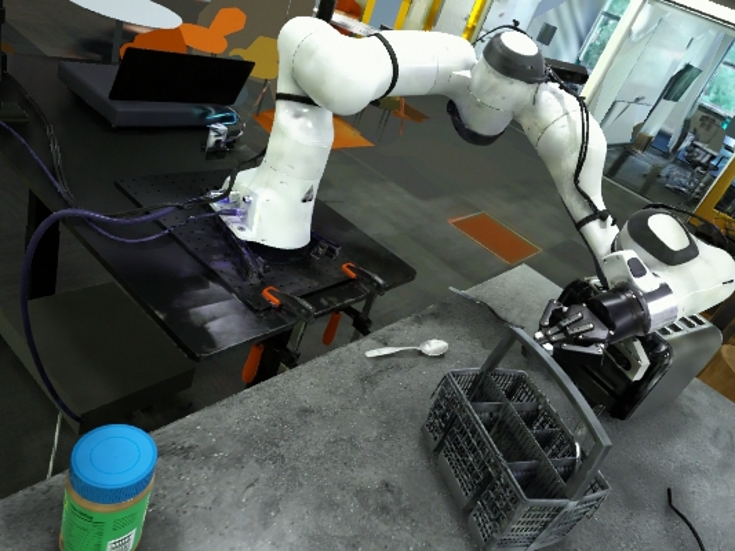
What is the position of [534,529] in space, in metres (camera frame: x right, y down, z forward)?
(0.218, 0.332, 0.719)

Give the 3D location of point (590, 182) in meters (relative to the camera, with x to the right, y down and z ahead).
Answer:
(0.401, -0.167, 0.988)

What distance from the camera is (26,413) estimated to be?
1.737 metres

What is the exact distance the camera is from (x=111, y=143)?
4.180 ft

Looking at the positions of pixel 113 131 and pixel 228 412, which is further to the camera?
pixel 113 131

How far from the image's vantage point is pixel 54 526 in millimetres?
563

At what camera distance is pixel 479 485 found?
714 mm

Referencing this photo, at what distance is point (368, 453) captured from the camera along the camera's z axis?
77.8 centimetres

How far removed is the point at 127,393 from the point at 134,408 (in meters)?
0.077

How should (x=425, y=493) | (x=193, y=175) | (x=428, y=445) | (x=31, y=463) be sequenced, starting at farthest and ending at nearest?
(x=31, y=463) → (x=193, y=175) → (x=428, y=445) → (x=425, y=493)

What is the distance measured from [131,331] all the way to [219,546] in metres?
1.303

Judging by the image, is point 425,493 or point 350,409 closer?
point 425,493

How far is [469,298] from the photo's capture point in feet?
4.088

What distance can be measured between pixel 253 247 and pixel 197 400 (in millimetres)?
1106

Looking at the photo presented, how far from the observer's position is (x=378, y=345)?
3.268 feet

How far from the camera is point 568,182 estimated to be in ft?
3.225

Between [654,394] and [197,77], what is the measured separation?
4.141 feet
